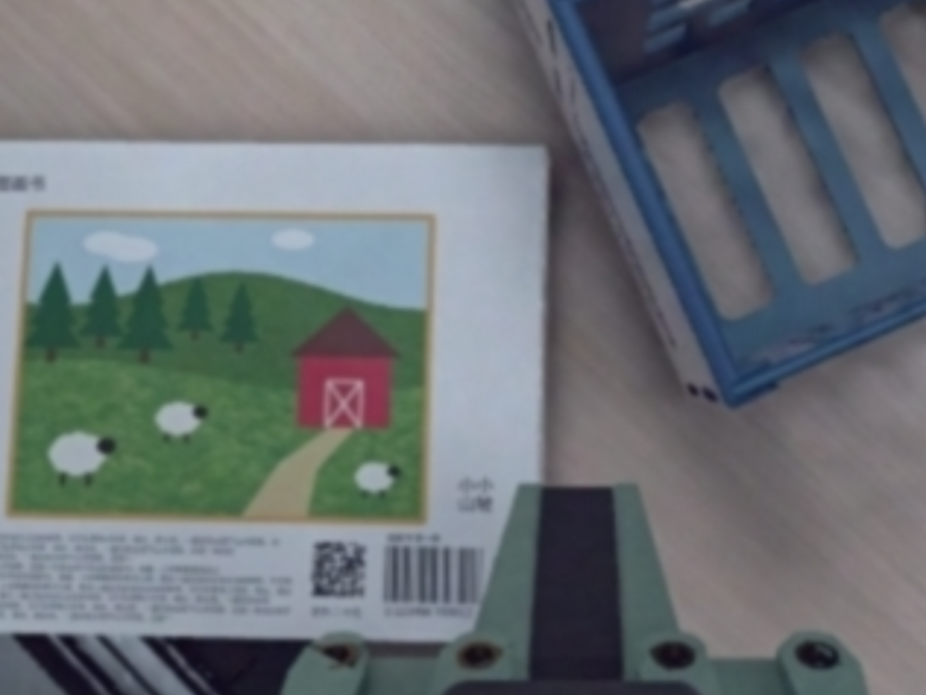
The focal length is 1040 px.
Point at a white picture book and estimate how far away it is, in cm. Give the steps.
Pixel: (168, 318)
Opposite edges: (185, 635), (195, 143)
Span in pixels = √((195 − 185)² + (635 − 143)²) = 492 px
Real span ≈ 12.5 cm
Distance = focal length × real span / span in pixels = 1040 × 12.5 / 492 = 26.4 cm
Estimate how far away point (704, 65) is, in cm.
28.1
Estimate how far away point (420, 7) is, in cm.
29.0
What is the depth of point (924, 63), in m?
0.286
